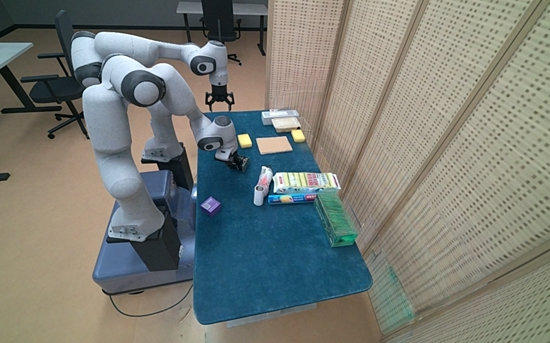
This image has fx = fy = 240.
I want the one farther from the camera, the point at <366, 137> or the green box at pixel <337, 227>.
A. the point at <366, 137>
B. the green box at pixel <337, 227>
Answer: A
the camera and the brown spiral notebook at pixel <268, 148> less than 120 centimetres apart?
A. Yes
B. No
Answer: B
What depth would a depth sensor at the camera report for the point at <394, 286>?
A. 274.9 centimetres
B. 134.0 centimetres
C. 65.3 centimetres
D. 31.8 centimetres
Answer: B
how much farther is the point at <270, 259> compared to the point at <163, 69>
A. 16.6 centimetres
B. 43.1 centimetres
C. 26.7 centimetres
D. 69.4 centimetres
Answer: C
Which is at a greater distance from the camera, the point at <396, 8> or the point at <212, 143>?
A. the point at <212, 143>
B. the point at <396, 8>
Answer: B
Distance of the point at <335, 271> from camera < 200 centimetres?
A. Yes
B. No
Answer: A
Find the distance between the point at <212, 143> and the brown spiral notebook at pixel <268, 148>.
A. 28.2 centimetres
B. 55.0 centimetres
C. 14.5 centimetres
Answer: B
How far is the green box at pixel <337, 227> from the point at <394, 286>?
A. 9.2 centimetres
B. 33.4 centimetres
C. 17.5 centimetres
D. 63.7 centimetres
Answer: D
